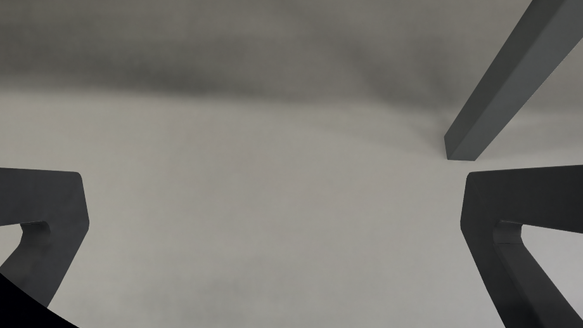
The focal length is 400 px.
| the spot at (49, 229) distance from viewpoint | 8.0 centimetres. |
| the spot at (530, 64) z-depth | 38.5 centimetres. |
| direct distance the spot at (57, 199)–the spot at (530, 64) | 42.6 centimetres. |
| nearer to lens (the spot at (15, 306) / the spot at (57, 199)) | The spot at (15, 306). |
| the spot at (63, 199) depth | 8.5 centimetres. |
| the spot at (524, 210) camera distance | 7.0 centimetres. |
| the spot at (524, 184) z-depth | 7.0 centimetres. |
